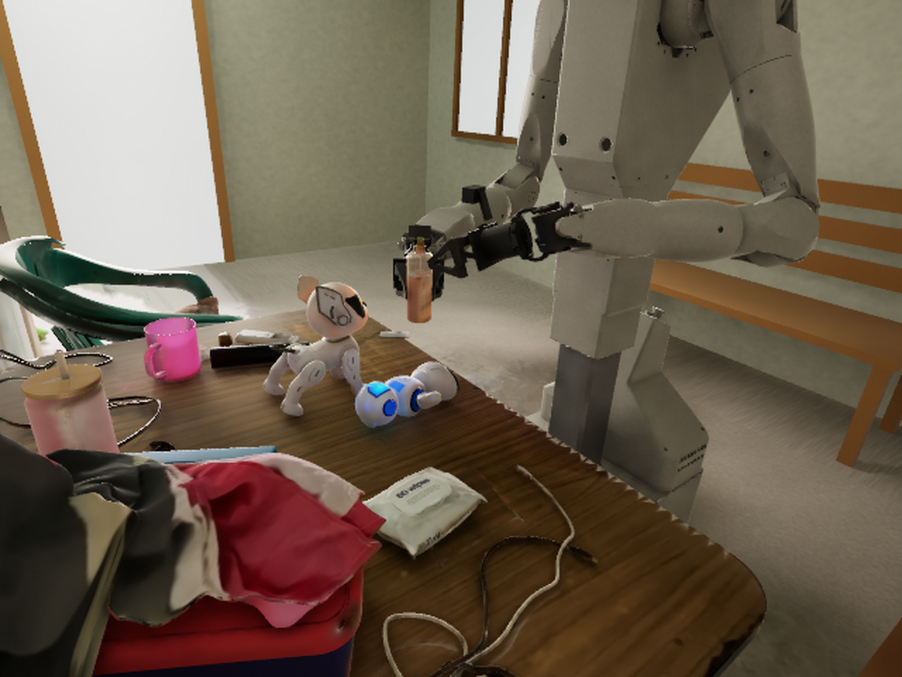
Tell me the width of the pink plastic mug seen at column 172, row 356 in the real world.
(A) 19 centimeters
(B) 9 centimeters
(B) 9 centimeters

Find the depth of the white robot dog toy seen at column 336, row 346.
(A) 91 centimeters
(B) 183 centimeters
(A) 91 centimeters

I want to know how far the pink bottle seen at column 420, row 308 is from the camera.
(A) 101 centimeters
(B) 52 centimeters
(C) 196 centimeters
(A) 101 centimeters

Which is the closer of the two, the pink plastic mug seen at column 172, row 356 or the green plastic chair seen at column 82, row 318?
(A) the green plastic chair
(B) the pink plastic mug
(B) the pink plastic mug

